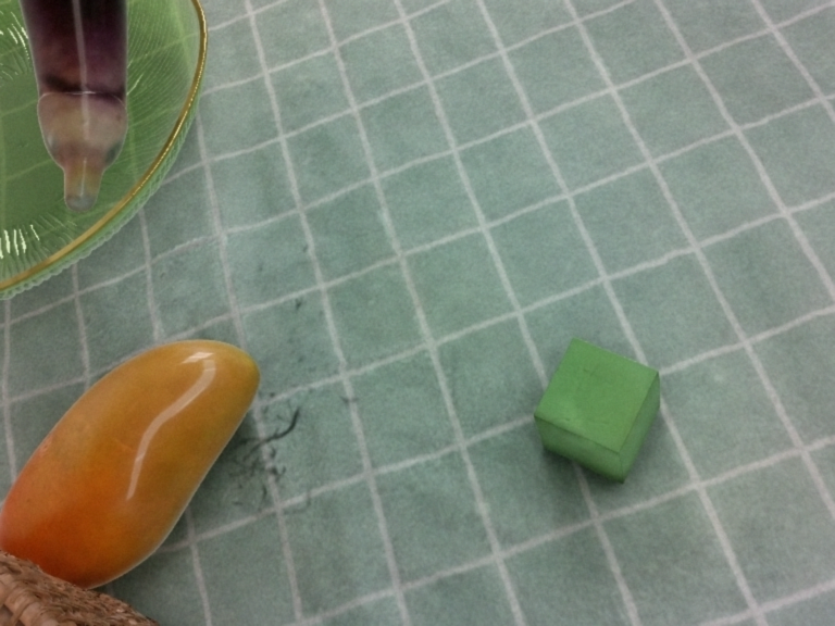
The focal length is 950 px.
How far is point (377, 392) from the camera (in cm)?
39.9
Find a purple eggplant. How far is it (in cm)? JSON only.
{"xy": [72, 83], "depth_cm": 32.0}
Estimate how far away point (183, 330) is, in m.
0.43
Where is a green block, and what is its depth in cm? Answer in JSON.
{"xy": [595, 420], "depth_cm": 33.6}
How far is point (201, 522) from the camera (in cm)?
39.0
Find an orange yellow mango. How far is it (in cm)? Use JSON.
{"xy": [114, 448], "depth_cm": 35.2}
